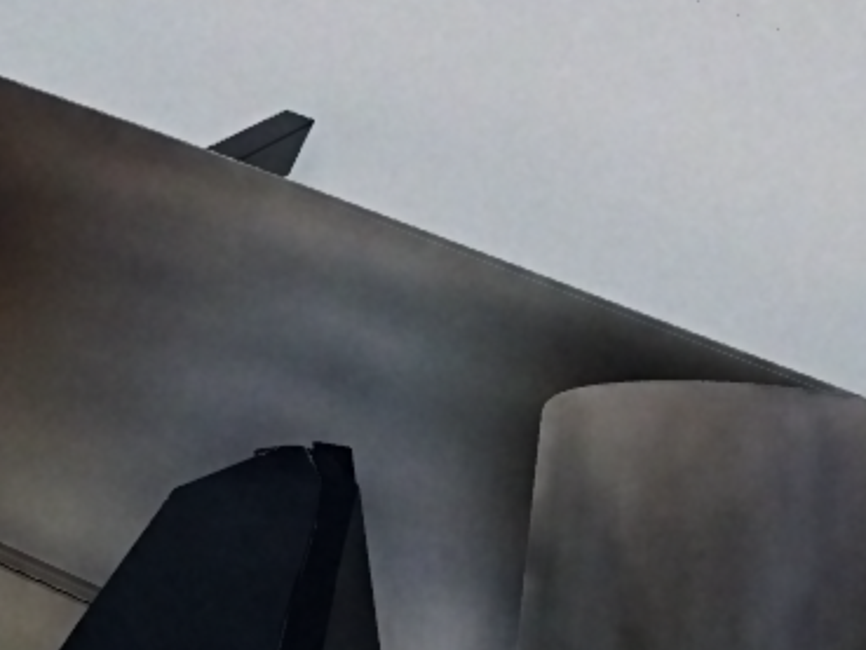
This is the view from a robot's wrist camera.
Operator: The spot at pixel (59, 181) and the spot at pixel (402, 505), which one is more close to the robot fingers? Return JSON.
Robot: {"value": "spot at pixel (402, 505)"}
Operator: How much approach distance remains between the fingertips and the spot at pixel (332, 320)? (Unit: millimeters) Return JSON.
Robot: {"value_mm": 26}
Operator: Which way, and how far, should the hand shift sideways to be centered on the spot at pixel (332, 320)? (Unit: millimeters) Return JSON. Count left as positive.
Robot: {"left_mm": 33}
